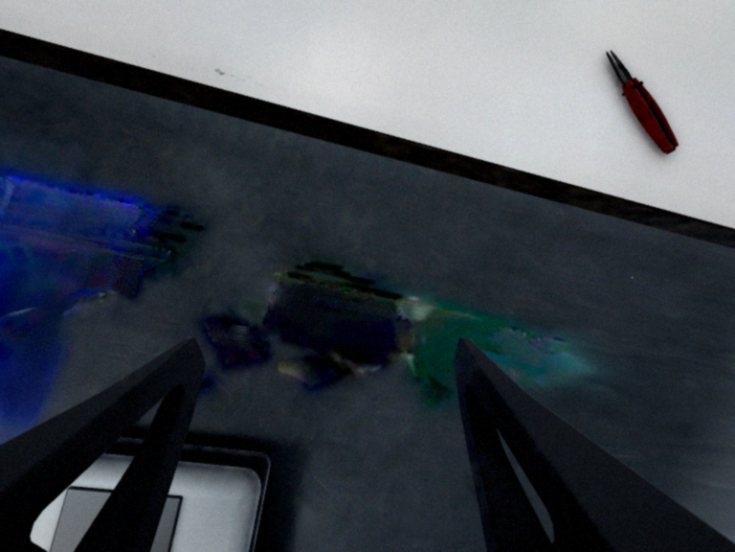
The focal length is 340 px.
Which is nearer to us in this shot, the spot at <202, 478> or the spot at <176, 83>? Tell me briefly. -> Closer: the spot at <176, 83>
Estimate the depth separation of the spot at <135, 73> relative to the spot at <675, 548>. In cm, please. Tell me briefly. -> The spot at <135, 73> sits 17.1 centimeters further back.
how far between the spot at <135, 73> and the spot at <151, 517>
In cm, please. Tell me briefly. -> roughly 24.8 centimeters
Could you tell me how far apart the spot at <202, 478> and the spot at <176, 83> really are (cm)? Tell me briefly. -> Approximately 72.1 centimeters.
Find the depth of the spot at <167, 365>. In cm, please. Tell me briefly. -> Roughly 9.9 centimeters from the viewpoint.
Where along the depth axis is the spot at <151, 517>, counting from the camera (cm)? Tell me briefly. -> The depth is 9.4 centimeters.
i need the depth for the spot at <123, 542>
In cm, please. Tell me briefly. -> About 8.7 centimeters from the camera.
